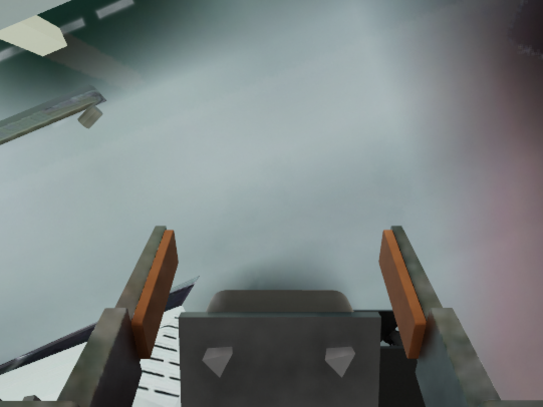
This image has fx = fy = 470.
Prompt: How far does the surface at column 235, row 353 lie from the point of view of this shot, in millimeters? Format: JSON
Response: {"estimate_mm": 62}

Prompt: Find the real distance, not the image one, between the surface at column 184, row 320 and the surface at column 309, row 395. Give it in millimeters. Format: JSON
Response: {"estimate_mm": 20}

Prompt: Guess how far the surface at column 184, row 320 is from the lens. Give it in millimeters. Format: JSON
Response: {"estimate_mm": 62}

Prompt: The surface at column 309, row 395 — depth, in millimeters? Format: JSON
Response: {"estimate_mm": 63}

